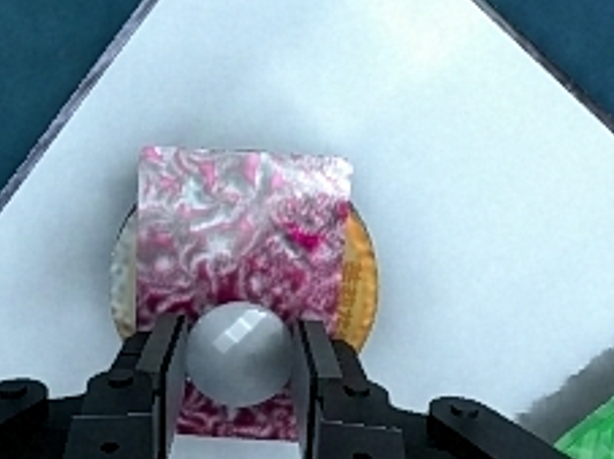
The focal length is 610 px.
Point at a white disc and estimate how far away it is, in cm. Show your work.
Position in the image: (232, 370)
Edges: (184, 354), (292, 354)
Apparent size = 292 - 184 = 108 px
Actual size ≈ 2.8 cm
Distance = focal length × actual size / apparent size = 610 × 2.8 / 108 = 15.8 cm
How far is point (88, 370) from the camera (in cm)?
20.3
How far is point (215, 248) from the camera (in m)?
0.16
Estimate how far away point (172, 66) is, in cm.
17.8
